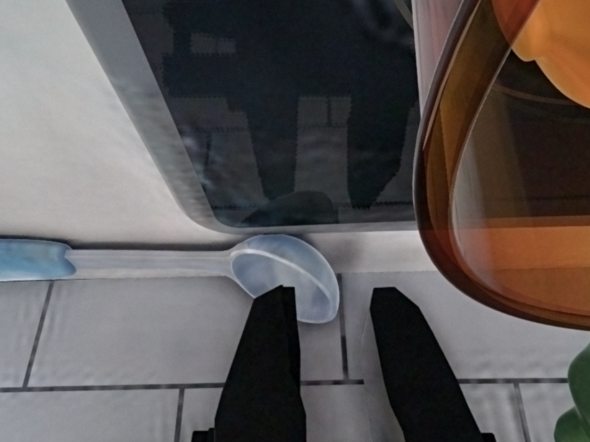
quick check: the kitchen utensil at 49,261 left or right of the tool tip left
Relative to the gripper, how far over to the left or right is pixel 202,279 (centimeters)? 4.1 left
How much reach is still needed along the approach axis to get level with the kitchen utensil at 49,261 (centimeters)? 1.2
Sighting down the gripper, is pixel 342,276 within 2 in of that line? yes
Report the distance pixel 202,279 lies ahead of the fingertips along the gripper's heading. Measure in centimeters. 2.7
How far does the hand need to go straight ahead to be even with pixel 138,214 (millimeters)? 15
